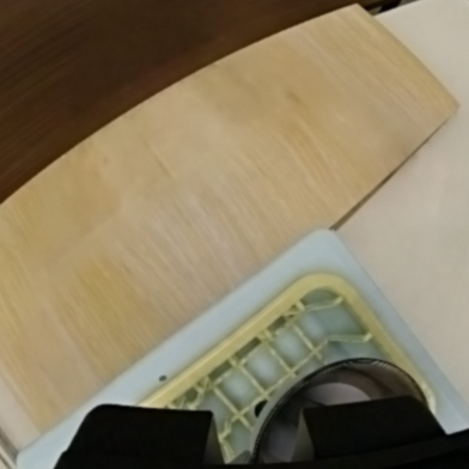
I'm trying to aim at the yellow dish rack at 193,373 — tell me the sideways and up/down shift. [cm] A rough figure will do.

Move 3 cm left and 1 cm up to align with the yellow dish rack at 193,373.

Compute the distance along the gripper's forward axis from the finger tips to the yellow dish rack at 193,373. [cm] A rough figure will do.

5 cm forward.

